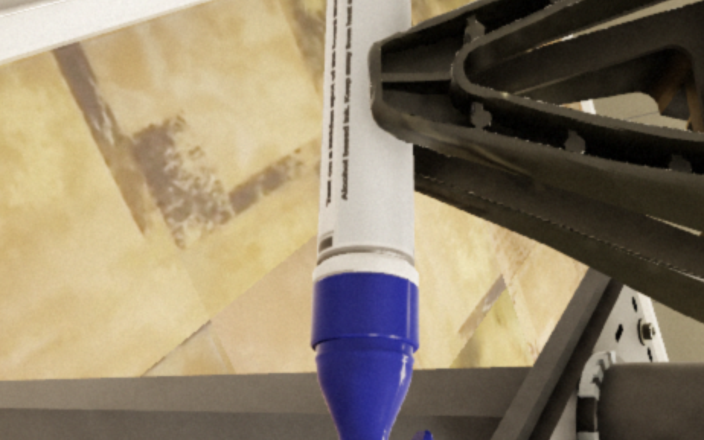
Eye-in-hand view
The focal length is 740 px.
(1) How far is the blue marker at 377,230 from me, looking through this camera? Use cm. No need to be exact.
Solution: ~10 cm.
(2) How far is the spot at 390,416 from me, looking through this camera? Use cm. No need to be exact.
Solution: ~10 cm.
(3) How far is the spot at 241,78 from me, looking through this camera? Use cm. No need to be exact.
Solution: ~141 cm.
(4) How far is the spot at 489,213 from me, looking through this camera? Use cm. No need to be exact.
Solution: ~12 cm.
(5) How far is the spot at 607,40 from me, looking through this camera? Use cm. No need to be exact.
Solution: ~13 cm.
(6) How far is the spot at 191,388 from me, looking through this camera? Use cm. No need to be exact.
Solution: ~55 cm.
